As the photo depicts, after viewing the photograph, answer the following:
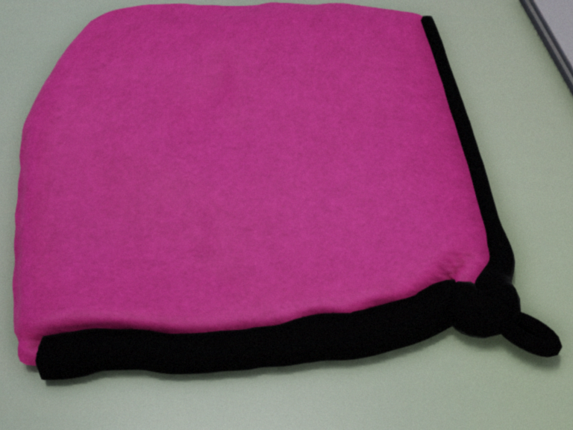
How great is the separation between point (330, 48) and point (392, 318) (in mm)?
123

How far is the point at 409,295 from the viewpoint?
0.28 m

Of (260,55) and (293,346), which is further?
(260,55)

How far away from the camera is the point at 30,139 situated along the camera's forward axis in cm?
32.8

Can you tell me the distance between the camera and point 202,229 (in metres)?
0.30

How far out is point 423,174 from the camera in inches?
12.18

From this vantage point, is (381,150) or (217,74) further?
(217,74)

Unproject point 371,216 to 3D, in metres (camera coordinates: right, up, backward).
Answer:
(0.029, -0.001, -0.299)

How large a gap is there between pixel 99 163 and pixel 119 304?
63 millimetres

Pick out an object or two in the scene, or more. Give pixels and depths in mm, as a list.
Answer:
- pink cloth (349, 201): 304 mm

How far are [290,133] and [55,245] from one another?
0.09 metres

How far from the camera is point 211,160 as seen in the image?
317 millimetres

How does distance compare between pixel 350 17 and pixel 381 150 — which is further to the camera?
pixel 350 17

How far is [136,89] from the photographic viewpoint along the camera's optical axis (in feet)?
1.11

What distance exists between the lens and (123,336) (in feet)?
0.91

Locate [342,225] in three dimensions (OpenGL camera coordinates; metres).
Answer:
(0.019, -0.004, -0.298)

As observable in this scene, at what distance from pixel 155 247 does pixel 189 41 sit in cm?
9.9

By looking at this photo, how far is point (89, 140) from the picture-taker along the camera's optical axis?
12.80 inches
